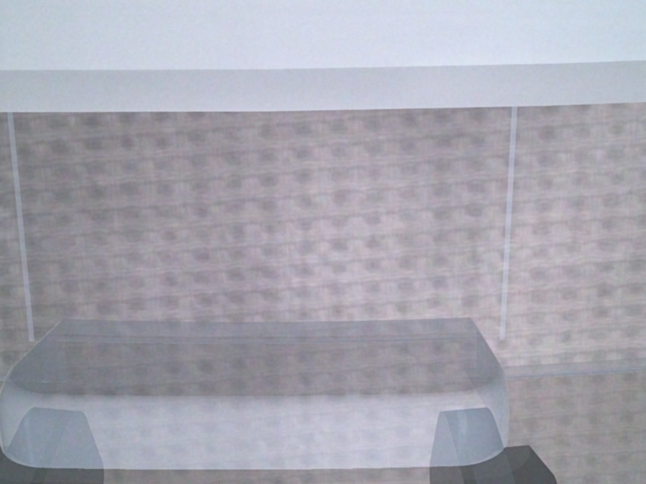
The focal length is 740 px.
At what distance from the camera does the spot at x=509, y=4 appear? (Unit: centimeters) Leave out the unit.
=> 3.3
what is distance of the spot at x=385, y=79 to the camera
(Unit: centimeters) Leave out the unit.
=> 3.4
What is the depth value of the spot at x=32, y=37? (Unit: centimeters) Leave out the unit.
=> 3.3
